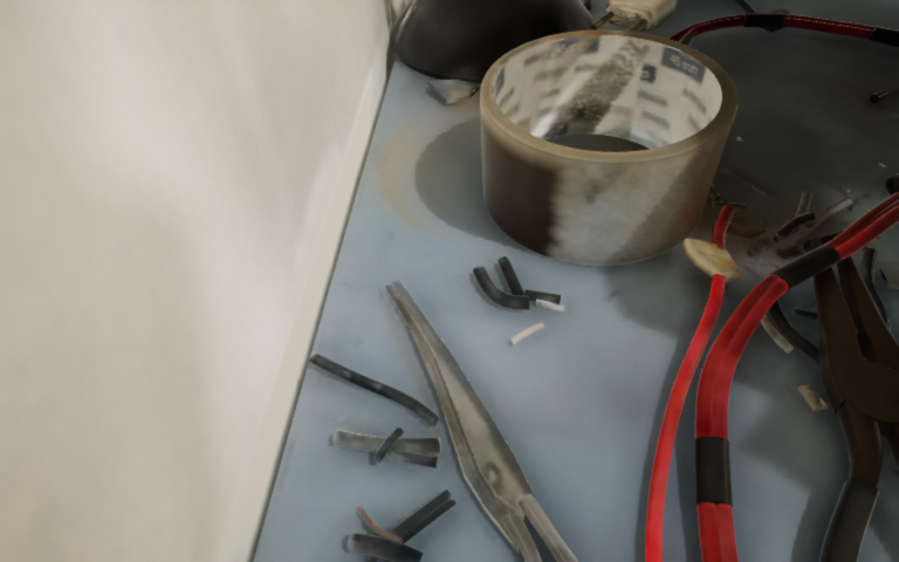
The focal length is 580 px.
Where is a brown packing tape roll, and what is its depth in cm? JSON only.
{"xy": [588, 81], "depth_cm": 23.9}
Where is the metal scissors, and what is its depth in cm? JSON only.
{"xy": [505, 501], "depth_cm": 14.7}
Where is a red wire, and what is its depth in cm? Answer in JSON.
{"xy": [719, 262], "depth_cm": 18.7}
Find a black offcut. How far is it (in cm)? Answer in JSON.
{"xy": [405, 398], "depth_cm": 17.1}
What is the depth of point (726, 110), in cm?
18.5
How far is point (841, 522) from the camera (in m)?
0.135
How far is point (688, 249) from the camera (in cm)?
19.2
